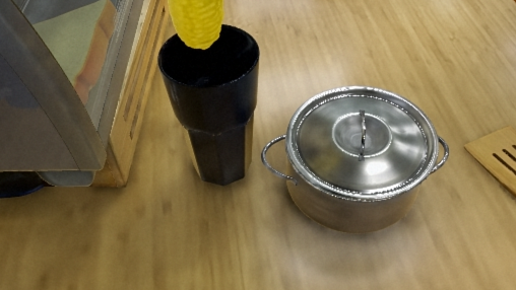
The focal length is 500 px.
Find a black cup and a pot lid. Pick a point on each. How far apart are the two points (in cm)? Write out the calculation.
Black cup: pixel (229, 104), depth: about 36.5 cm
Pot lid: pixel (352, 134), depth: about 41.2 cm
Difference in the image plane: about 10.3 cm
Depth difference = 41.2 - 36.5 = 4.7 cm
Straight-line distance = sqrt(difference in the image plane^2 + depth difference^2) = sqrt(10.3^2 + 4.7^2) = 11.3 cm
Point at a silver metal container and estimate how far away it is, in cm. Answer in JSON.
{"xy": [357, 214], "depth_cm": 38.1}
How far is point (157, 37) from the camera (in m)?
0.578
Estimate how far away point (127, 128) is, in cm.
45.8
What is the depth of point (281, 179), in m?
0.454
